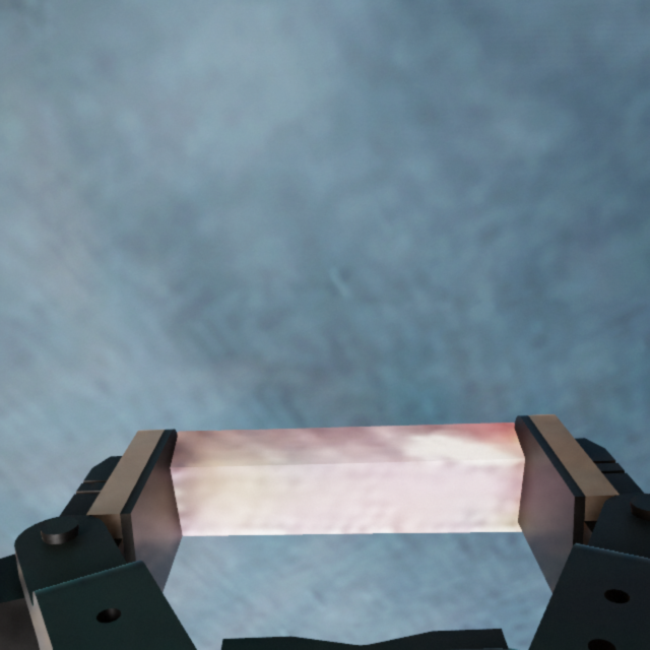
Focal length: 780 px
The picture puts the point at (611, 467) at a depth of 0.132 m.
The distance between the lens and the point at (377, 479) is 0.146 m.
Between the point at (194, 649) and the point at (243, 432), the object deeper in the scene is the point at (243, 432).
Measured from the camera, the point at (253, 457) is 0.146 m away.
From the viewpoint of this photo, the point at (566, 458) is 0.127 m away.
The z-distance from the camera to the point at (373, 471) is 0.145 m.
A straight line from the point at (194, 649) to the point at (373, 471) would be 0.074 m long.
